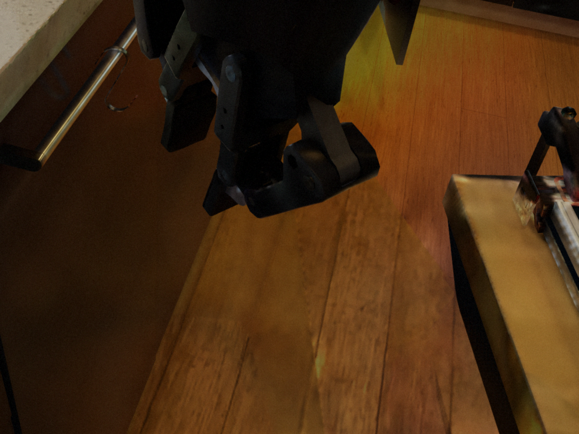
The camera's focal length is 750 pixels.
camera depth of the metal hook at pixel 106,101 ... 686 mm.
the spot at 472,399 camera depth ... 1450 mm.
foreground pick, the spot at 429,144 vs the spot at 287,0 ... The spot at 287,0.
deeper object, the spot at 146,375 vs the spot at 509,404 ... The spot at 146,375.
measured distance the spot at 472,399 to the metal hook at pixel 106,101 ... 1035 mm.
